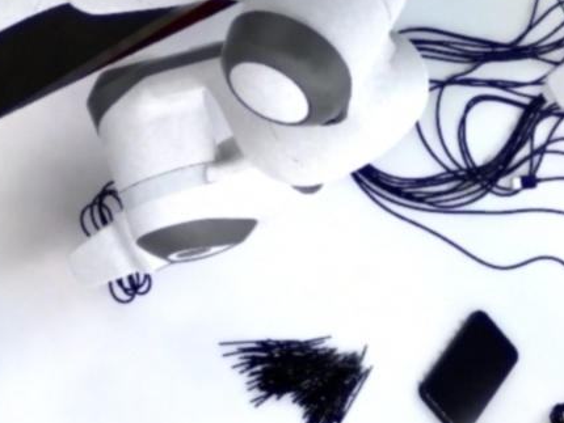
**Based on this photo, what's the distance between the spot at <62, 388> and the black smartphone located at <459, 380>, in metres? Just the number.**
0.49

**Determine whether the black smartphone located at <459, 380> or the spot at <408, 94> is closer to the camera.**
spot at <408, 94>

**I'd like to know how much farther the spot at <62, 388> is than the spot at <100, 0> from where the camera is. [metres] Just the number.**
0.47

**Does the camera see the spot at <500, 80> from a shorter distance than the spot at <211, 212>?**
no

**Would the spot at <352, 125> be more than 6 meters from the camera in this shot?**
no

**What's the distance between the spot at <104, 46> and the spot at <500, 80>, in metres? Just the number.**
0.43

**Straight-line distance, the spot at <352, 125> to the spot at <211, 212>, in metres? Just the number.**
0.30

